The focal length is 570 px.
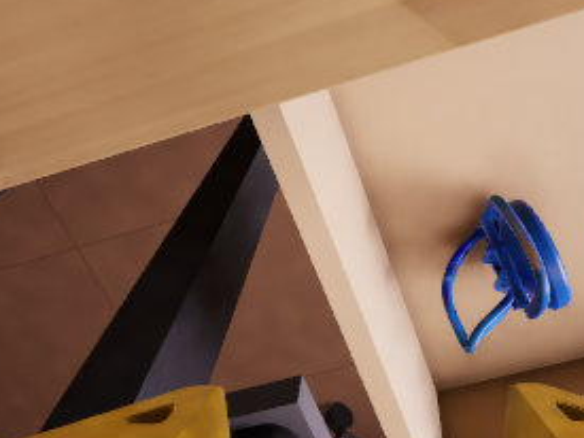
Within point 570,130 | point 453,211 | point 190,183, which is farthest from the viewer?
point 190,183

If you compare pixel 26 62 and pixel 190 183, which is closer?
pixel 26 62

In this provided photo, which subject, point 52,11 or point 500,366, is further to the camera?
point 500,366

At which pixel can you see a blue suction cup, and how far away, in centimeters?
[521,239], 24.1 centimeters

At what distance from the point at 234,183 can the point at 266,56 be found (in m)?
0.310

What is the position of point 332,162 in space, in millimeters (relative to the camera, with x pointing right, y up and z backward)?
(17, 24, -238)

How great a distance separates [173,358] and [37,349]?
104.2 centimetres

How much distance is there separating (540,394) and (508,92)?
214 millimetres

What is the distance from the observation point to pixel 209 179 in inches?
18.60

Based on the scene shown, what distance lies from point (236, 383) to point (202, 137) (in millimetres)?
526

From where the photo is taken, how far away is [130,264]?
1096mm

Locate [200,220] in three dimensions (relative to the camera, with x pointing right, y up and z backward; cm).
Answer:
(-6.0, 0.0, -40.3)

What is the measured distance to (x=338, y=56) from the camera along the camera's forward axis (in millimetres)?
132

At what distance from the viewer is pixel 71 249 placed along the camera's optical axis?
109.6cm

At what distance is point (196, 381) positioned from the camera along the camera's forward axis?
0.999ft

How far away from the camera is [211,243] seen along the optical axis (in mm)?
363

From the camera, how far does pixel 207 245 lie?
14.28 inches

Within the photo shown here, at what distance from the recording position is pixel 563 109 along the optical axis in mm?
265
